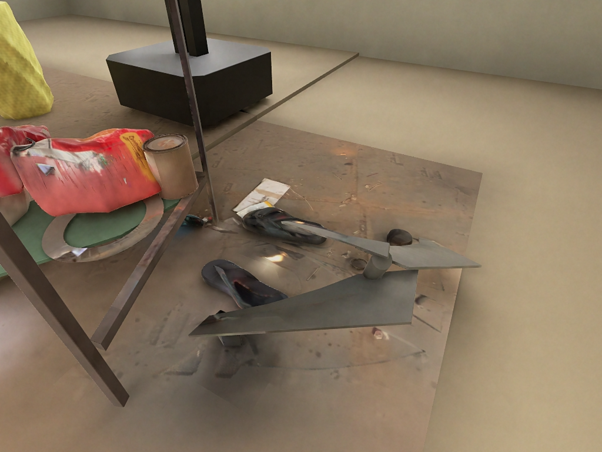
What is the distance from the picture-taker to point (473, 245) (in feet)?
3.36

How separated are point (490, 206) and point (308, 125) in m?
0.91

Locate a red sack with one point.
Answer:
(118,162)

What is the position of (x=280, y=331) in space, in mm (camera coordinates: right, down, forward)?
(-39, 199, 636)

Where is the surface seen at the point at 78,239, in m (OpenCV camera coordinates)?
(-0.493, 0.031, 0.748)

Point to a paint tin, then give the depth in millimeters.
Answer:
[178,176], 831 millimeters

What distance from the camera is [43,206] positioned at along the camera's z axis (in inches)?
28.04

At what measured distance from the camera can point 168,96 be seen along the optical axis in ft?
4.82

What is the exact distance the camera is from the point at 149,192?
0.82 metres

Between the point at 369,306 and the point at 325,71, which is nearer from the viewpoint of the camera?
the point at 369,306

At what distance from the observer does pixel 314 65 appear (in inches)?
96.10

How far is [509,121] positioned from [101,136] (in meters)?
1.86

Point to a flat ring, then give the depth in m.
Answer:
[153, 202], 0.846 m

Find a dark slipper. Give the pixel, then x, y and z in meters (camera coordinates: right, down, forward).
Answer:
[247,289], at (-0.135, 0.159, 0.848)

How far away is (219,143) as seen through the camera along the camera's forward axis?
1523 millimetres

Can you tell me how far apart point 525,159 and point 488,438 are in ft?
4.02

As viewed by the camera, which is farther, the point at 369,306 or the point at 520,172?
the point at 520,172

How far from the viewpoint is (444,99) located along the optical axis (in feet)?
6.57

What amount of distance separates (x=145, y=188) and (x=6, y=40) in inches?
51.94

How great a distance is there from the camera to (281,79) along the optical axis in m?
2.18

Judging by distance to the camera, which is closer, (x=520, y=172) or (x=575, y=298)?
(x=575, y=298)
